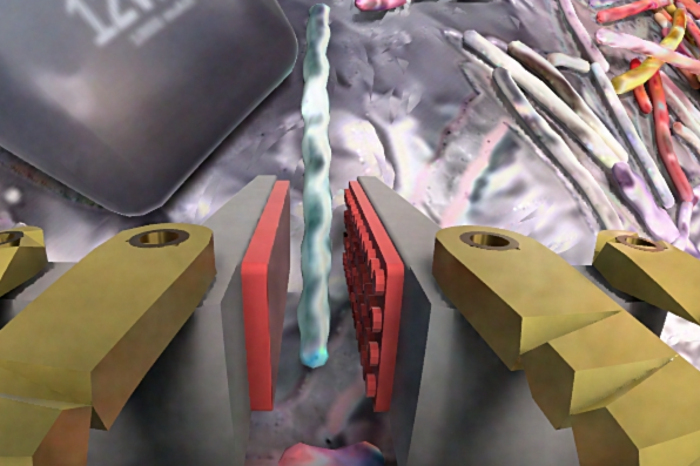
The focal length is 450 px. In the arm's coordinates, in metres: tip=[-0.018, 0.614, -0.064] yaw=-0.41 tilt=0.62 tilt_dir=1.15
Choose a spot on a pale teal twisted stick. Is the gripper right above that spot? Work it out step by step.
Pale teal twisted stick: at (318, 237)
Where the gripper would land: (316, 238)
Error right in the picture: about 0.001 m
Error up in the picture: about 0.000 m
Picture right, in the arm's axes = (cos(yaw), sin(yaw)) = (cos(-0.41), sin(-0.41)) = (0.917, -0.399)
Picture up, in the arm's axes = (-sin(yaw), cos(yaw)) = (0.399, 0.917)
Move = error right * picture right + error up * picture up = 0.001 * (0.917, -0.399) + 0.000 * (0.399, 0.917) = (0.001, 0.000) m
Target = tip + move = (-0.018, 0.614) + (0.001, 0.000) = (-0.017, 0.614) m
Distance to move = sqrt(0.001^2 + 0.000^2) = 0.001 m
Lined up (within 0.02 m)? 0.001 < 0.02, so yes
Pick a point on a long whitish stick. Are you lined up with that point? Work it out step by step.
Long whitish stick: at (580, 173)
Where the gripper would land: (316, 238)
Error right in the picture: about 0.082 m
Error up in the picture: about 0.024 m
Picture right, in the arm's axes = (cos(yaw), sin(yaw)) = (cos(-0.41), sin(-0.41)) = (0.917, -0.399)
Picture up, in the arm's axes = (-sin(yaw), cos(yaw)) = (0.399, 0.917)
Move = error right * picture right + error up * picture up = 0.082 * (0.917, -0.399) + 0.024 * (0.399, 0.917) = (0.085, -0.011) m
Target = tip + move = (-0.018, 0.614) + (0.085, -0.011) = (0.067, 0.603) m
Distance to move = sqrt(0.085^2 + (-0.011)^2) = 0.086 m
Lined up (within 0.02 m)? 0.086 >= 0.02, so no
